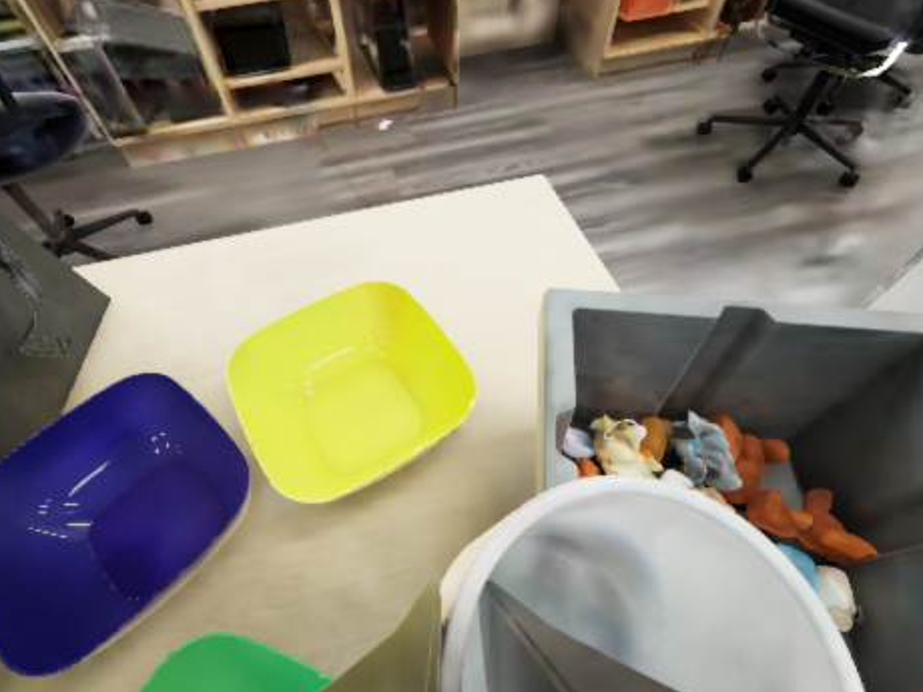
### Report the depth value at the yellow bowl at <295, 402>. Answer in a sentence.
The distance from the camera to the yellow bowl at <295, 402> is 48.1 cm.

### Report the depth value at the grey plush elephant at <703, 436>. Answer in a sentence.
The distance from the camera to the grey plush elephant at <703, 436> is 36.9 cm.

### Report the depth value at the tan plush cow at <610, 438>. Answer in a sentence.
The distance from the camera to the tan plush cow at <610, 438> is 36.4 cm.

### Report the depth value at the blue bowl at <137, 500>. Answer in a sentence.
The distance from the camera to the blue bowl at <137, 500> is 43.8 cm.

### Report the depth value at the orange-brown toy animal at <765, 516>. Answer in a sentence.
The distance from the camera to the orange-brown toy animal at <765, 516> is 35.3 cm.

